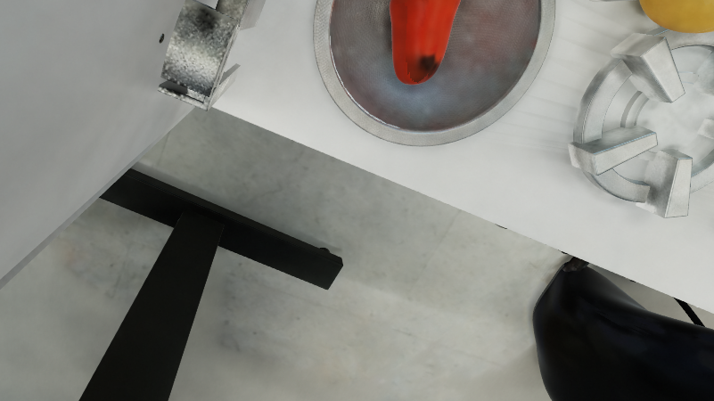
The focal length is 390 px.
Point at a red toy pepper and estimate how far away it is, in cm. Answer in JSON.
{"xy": [414, 21], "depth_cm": 27.8}
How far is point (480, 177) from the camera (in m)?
0.296
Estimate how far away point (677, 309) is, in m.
0.910
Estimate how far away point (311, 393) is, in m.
0.962
